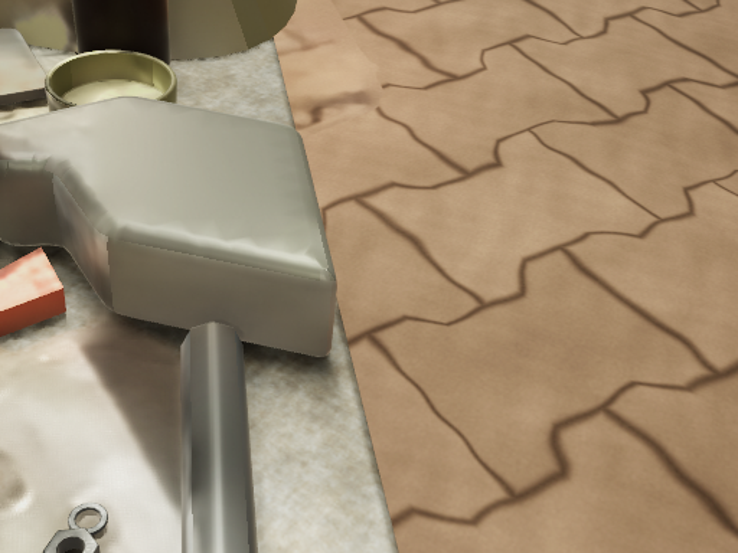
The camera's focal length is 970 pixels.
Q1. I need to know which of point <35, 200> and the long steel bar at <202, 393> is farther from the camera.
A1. Farther: point <35, 200>

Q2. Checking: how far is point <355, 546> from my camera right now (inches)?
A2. Roughly 11.8 in.

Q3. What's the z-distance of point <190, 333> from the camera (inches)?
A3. I'd estimate 13.3 in.

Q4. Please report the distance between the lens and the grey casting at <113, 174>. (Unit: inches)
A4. It's 14.3 in away.

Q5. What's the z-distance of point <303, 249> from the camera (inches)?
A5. Around 13.3 in.

